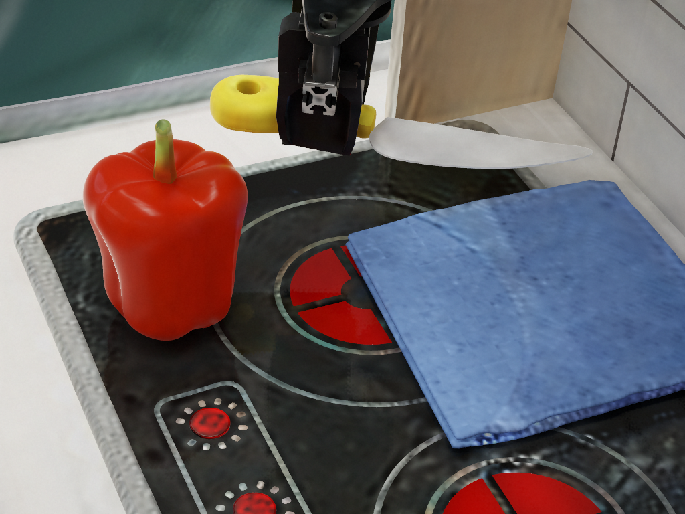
Input: What's the depth to the red capsicum?
1) 20.2 cm 2) 42.6 cm
Output: 2
Input: Depth of the blue cloth from the viewer?
1) 48.4 cm 2) 155.9 cm 3) 279.8 cm 4) 86.9 cm
Output: 1
Input: Determine whether the red capsicum is wider than 2.8 cm.
1) No 2) Yes
Output: 2
Input: Compute the norm of the vector from the blue cloth at pixel (528, 288) to the red capsicum at pixel (174, 244).
1) 28.8 cm 2) 12.8 cm 3) 19.2 cm 4) 43.2 cm
Output: 2
